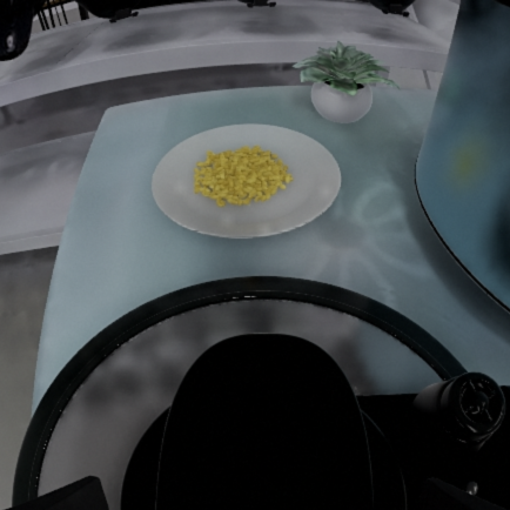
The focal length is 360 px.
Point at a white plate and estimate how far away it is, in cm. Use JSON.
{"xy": [176, 189], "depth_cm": 27.7}
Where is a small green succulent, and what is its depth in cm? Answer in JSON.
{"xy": [346, 66], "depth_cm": 31.7}
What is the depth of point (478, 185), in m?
0.17
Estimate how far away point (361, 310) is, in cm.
17.7
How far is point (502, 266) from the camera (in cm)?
17.8
